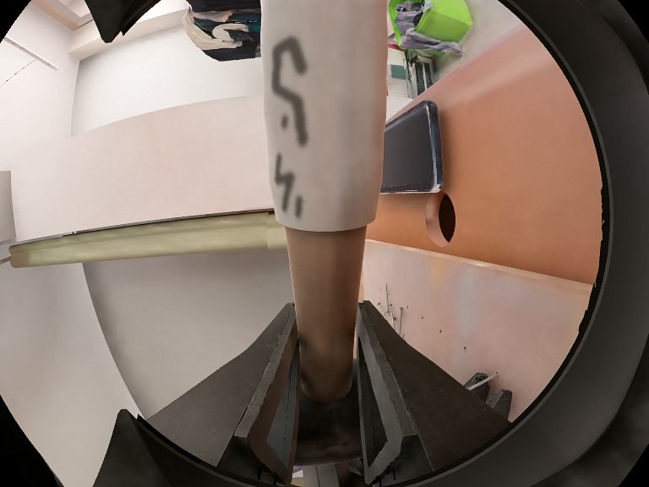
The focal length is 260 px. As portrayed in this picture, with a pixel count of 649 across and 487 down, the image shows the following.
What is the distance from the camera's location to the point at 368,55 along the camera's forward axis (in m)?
0.041

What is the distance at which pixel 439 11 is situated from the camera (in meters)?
0.718

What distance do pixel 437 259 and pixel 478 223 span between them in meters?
0.051

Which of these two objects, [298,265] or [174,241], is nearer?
[298,265]

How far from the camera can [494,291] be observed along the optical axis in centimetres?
13.6

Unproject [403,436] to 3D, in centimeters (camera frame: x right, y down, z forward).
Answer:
(1.3, 3.2, 3.4)

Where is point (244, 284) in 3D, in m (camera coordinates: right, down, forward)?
(-0.625, 0.321, 1.976)

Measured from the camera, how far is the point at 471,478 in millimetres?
10

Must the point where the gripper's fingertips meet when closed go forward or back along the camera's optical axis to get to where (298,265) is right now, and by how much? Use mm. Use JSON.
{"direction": "back", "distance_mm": 36}

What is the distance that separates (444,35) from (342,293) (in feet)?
4.525

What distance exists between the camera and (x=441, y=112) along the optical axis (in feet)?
0.615

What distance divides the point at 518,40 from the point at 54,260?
1.718 m

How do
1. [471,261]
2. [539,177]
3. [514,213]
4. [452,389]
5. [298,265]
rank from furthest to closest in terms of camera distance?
1. [471,261]
2. [514,213]
3. [539,177]
4. [298,265]
5. [452,389]

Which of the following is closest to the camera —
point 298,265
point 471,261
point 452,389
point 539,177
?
point 452,389

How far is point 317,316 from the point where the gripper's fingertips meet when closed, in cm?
3.1

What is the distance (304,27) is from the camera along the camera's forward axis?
0.120ft

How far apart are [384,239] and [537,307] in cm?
25.8

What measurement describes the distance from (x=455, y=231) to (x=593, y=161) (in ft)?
0.421

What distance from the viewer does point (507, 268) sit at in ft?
0.437

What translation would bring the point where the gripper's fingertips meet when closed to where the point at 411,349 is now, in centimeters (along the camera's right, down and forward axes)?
(2.0, -0.1, -4.1)

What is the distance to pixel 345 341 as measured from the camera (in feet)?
0.256

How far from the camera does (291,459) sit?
0.067 metres

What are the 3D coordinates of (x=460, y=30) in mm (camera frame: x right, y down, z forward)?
(616, -969, 800)

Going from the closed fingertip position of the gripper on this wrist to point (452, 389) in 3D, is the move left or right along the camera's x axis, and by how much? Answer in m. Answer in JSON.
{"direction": "right", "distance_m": 0.024}

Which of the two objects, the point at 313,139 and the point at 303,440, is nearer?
the point at 313,139

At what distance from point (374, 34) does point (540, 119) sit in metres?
0.122
